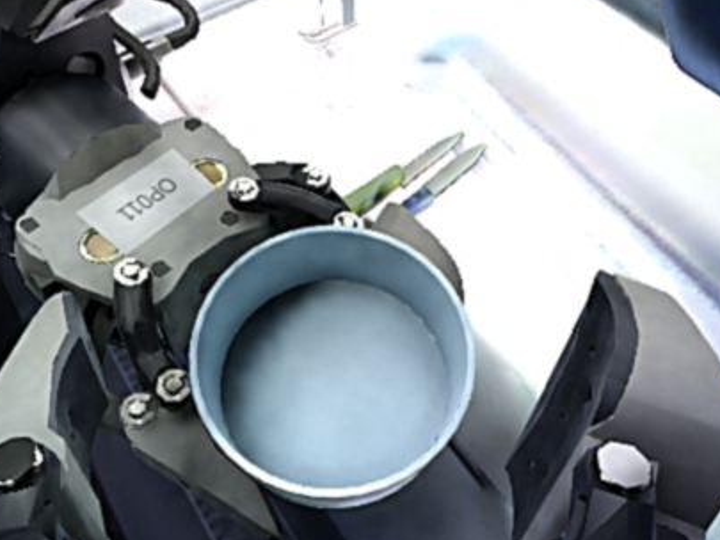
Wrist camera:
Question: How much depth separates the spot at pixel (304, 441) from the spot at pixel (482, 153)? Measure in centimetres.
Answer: It's 13.2 cm deeper.

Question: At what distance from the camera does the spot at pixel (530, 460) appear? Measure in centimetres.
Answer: 12.1 cm from the camera.

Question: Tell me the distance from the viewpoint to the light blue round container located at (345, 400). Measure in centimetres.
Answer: Maybe 16.3 cm.

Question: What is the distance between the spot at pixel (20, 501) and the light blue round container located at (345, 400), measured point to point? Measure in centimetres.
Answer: Estimated: 10.0 cm.

